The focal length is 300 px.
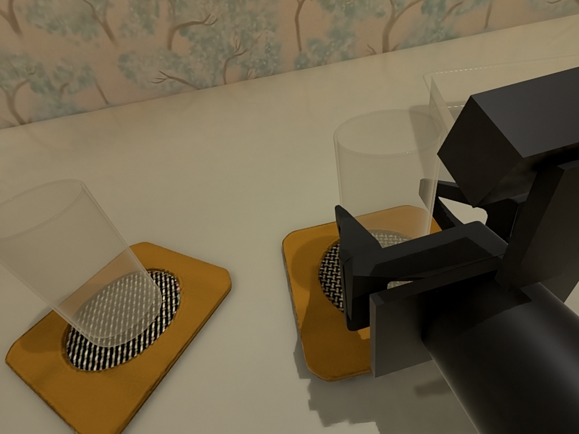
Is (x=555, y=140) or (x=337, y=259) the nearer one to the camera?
(x=555, y=140)

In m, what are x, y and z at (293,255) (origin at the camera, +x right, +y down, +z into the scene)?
(0.004, 0.035, 0.273)

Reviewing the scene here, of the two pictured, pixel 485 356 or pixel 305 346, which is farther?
pixel 305 346

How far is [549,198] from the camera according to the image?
0.250ft

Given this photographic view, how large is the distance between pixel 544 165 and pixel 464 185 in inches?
0.76

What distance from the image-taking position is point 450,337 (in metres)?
0.119

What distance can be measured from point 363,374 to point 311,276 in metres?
0.084

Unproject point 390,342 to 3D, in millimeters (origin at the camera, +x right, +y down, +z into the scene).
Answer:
(47, 57, 135)

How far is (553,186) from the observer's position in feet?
0.244

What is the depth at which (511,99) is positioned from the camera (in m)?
0.077

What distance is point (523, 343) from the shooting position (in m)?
0.101

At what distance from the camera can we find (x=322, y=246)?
0.904 ft

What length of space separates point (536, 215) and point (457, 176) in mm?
22

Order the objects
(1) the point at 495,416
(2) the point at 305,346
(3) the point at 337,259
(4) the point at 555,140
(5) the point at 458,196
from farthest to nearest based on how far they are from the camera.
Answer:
1. (3) the point at 337,259
2. (2) the point at 305,346
3. (5) the point at 458,196
4. (1) the point at 495,416
5. (4) the point at 555,140

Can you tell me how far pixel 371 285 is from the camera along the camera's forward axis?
0.134 metres

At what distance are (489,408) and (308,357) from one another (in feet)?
0.377

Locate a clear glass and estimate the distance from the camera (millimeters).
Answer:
(106, 280), 201 millimeters

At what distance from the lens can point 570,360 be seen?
0.306ft
